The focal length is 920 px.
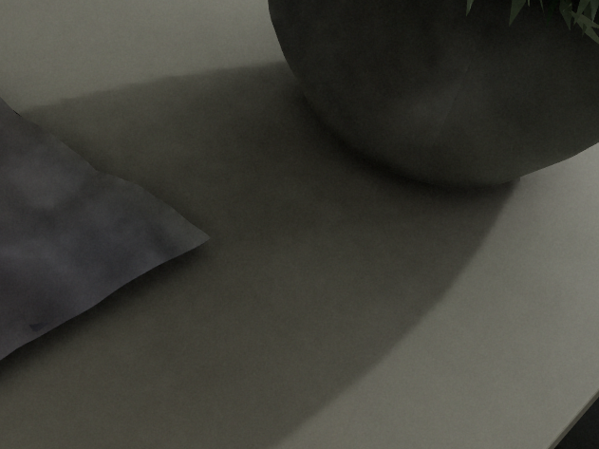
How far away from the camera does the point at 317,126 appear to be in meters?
0.221

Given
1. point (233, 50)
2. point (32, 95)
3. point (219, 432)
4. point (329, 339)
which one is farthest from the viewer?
point (233, 50)

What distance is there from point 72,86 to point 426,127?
8.2 centimetres

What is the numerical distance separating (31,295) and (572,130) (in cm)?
11.0

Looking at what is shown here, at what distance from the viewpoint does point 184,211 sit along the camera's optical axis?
0.188 m

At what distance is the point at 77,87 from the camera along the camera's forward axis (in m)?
0.211

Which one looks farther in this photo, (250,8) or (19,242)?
(250,8)

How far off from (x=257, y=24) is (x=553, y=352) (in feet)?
0.404

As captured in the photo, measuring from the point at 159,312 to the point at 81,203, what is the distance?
2.6 cm

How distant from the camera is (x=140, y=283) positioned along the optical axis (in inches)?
6.69

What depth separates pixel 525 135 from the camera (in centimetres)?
18.4

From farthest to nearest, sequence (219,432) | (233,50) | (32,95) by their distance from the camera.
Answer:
1. (233,50)
2. (32,95)
3. (219,432)

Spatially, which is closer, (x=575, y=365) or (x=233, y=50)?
(x=575, y=365)

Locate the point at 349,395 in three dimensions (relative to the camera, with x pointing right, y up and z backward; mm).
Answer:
(9, -30, -161)

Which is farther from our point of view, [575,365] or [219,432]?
[575,365]

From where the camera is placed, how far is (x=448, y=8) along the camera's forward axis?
0.546 ft

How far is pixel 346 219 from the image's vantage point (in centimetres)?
19.7

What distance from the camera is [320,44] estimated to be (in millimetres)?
186

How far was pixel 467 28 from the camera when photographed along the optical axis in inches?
6.60

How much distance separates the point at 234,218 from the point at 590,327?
7.7 cm

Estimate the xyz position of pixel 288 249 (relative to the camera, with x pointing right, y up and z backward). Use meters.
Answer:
(-0.002, -0.005, -0.186)

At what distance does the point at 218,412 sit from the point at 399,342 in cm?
4.0

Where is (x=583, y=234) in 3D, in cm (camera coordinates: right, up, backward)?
(6.6, -0.2, -21.3)
